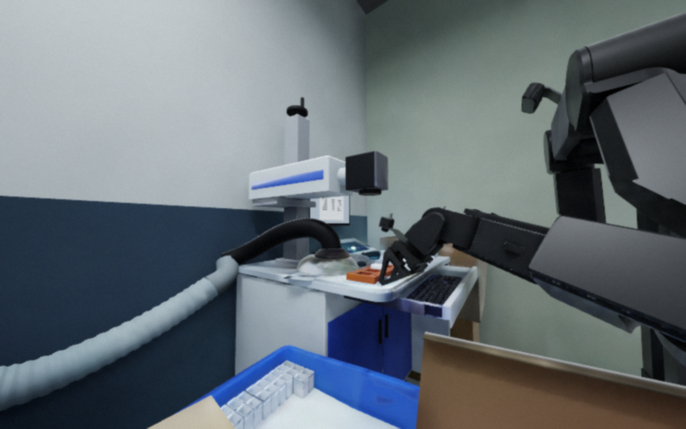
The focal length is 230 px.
Depth to the spot at column 124, row 221, please.
Answer: From the viewpoint of this photo, the spot at column 124, row 221 is 72.6 centimeters away.
Which has more distance from the camera: the orange fixture at column 370, row 277 or the spot at column 168, row 74?
Answer: Seen from the camera, of the spot at column 168, row 74 and the orange fixture at column 370, row 277 the further one is the spot at column 168, row 74.
Estimate the true distance between the spot at column 168, row 74 and the orange fixture at column 370, row 277.
Answer: The spot at column 168, row 74 and the orange fixture at column 370, row 277 sit about 101.1 centimeters from each other.
